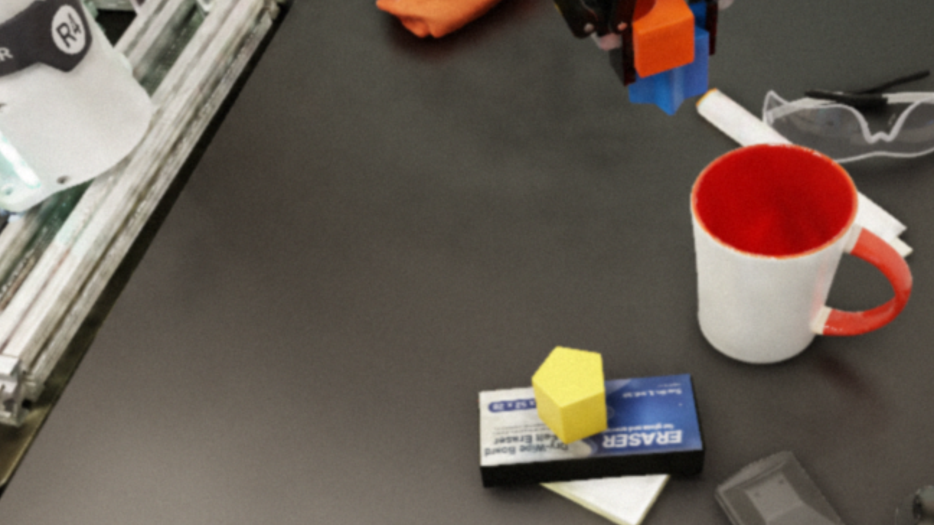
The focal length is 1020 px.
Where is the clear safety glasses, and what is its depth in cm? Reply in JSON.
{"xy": [843, 139], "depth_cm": 70.6}
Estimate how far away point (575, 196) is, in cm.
74.6
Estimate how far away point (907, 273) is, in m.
0.57
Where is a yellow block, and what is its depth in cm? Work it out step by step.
Pixel: (564, 393)
Edge pixels: (564, 347), (573, 441)
Apparent size = sqrt((573 - 564)^2 + (441 - 347)^2) = 94 px
Real size ≈ 5.4 cm
Distance from the camera = focal length * real size / apparent size = 1020 * 5.4 / 94 = 58.6 cm
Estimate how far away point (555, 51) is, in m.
0.84
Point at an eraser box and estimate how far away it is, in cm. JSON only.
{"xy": [634, 423], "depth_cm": 58.5}
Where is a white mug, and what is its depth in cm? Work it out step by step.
Pixel: (758, 218)
Edge pixels: (754, 144), (816, 333)
Apparent size = sqrt((816 - 754)^2 + (333 - 144)^2) = 199 px
Real size ≈ 12.1 cm
Distance from the camera = focal length * real size / apparent size = 1020 * 12.1 / 199 = 62.0 cm
